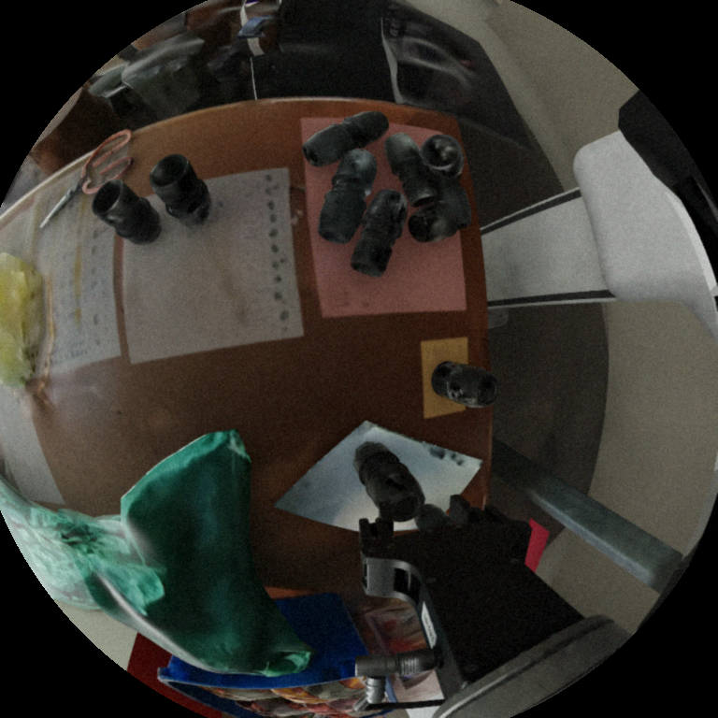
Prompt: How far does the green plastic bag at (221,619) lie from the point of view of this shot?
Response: roughly 156 mm

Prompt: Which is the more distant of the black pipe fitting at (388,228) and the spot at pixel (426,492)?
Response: the spot at pixel (426,492)

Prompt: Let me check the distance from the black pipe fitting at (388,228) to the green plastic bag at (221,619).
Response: roughly 449 mm

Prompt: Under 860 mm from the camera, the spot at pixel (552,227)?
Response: yep

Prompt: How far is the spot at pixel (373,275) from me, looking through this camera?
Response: roughly 281 mm

